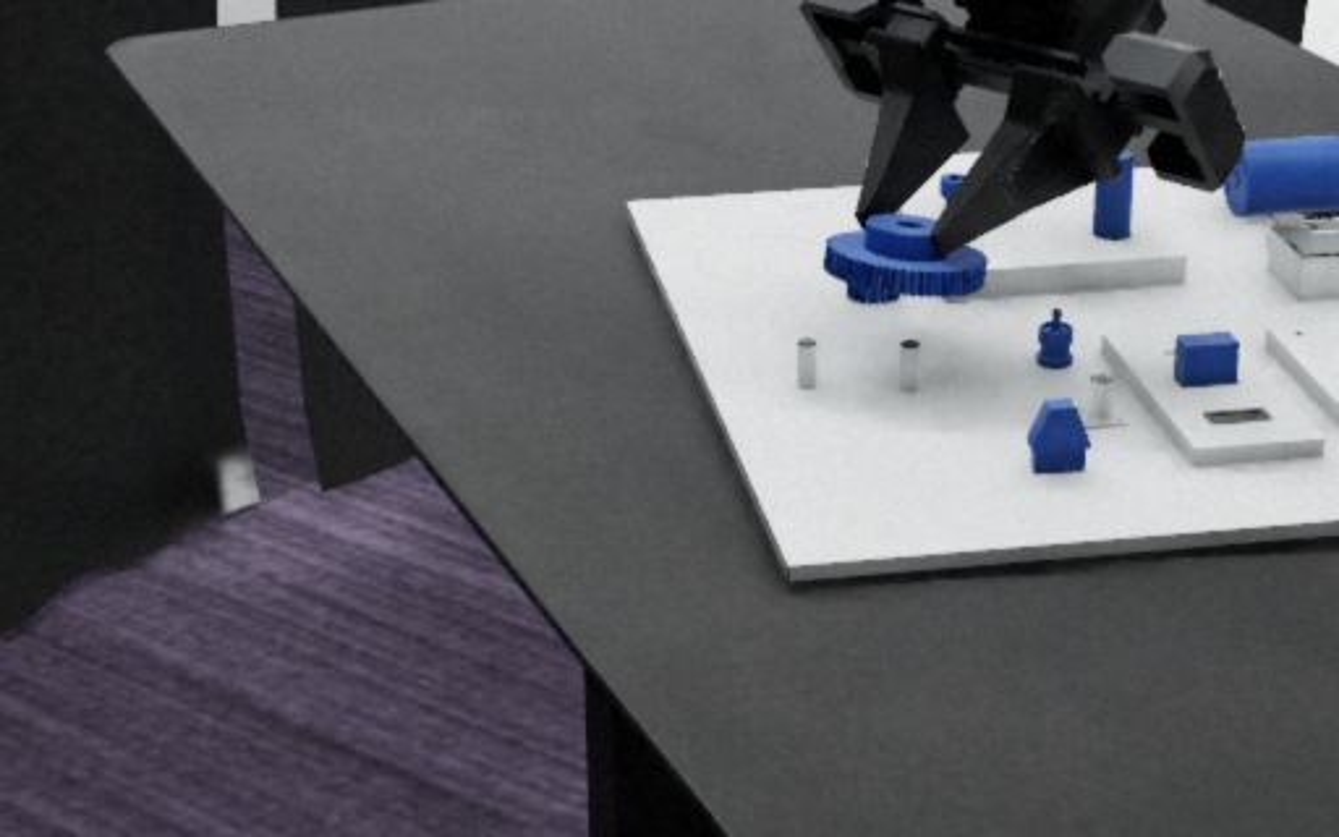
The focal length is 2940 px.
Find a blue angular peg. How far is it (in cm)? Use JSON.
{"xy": [1055, 440], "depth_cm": 106.2}
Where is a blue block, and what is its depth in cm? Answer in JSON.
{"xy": [1204, 359], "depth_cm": 111.7}
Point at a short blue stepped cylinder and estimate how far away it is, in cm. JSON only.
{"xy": [1052, 336], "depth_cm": 115.5}
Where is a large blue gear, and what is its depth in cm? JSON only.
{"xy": [898, 247], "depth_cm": 111.9}
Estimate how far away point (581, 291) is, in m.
1.268
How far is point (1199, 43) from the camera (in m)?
1.598
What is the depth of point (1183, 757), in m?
0.899
